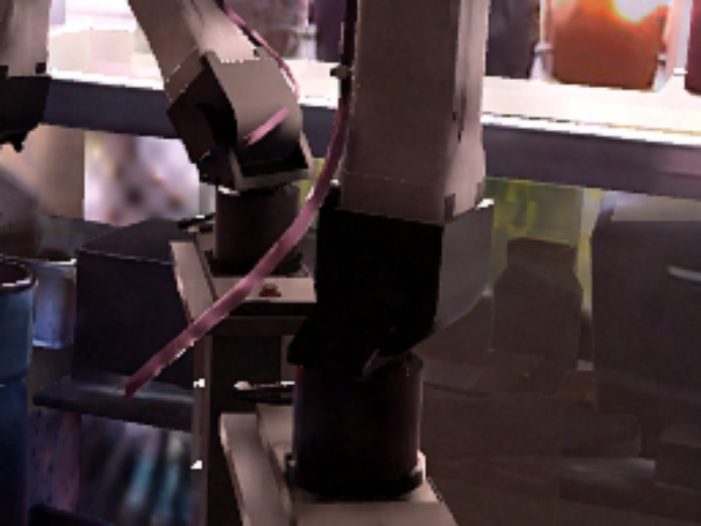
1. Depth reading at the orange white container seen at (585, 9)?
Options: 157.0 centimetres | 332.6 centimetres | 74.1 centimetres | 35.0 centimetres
157.0 centimetres
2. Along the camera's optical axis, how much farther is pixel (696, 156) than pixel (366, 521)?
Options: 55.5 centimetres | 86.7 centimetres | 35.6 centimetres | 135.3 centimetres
55.5 centimetres
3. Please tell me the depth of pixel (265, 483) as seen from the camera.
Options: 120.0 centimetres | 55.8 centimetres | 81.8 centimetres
81.8 centimetres
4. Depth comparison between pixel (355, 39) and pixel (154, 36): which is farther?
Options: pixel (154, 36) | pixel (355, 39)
pixel (154, 36)
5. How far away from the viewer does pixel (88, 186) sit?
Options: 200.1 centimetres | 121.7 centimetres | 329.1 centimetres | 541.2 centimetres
200.1 centimetres
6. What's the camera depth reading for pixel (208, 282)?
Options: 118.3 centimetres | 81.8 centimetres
118.3 centimetres
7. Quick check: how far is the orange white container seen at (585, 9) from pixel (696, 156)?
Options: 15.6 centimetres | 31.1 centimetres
31.1 centimetres
